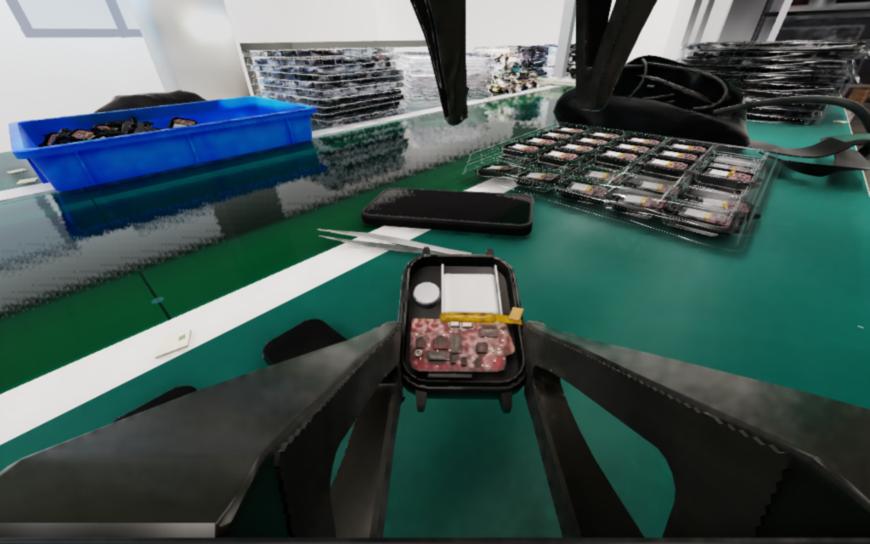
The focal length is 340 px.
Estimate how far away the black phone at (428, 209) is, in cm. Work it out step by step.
Physical size ~ 16.4 cm
Edges: (365, 206), (533, 215)
Size in the image = sqrt((533 - 365)**2 + (215 - 206)**2) = 168 px
Depth = focal length * physical size / size in the image = 340 * 16.4 / 168 = 33.2 cm
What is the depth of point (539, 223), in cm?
32.9
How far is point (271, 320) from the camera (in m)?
0.218
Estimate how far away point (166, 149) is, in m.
0.472
